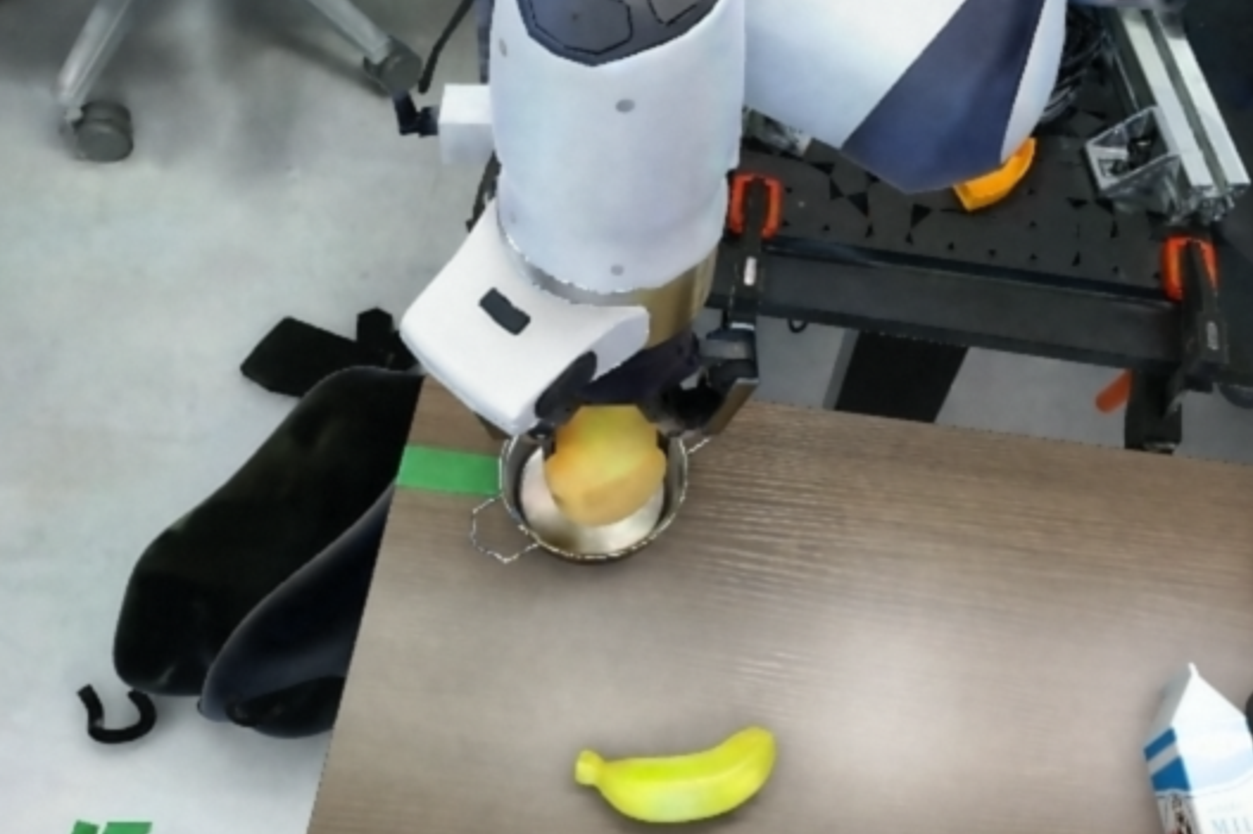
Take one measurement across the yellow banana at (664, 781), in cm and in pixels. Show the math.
Physical size ≈ 8.3 cm
Edges: (600, 791), (772, 766)
Apparent size = sqrt((772 - 600)^2 + (791 - 766)^2) = 174 px
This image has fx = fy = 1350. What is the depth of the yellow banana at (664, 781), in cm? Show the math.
Distance = focal length * physical size / apparent size = 1350 * 8.3 / 174 = 64.4 cm
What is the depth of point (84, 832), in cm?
126.4
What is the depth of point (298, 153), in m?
1.723
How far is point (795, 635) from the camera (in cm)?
70.4
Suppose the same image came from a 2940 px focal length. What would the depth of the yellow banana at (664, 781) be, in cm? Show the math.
Distance = focal length * physical size / apparent size = 2940 * 8.3 / 174 = 140.2 cm
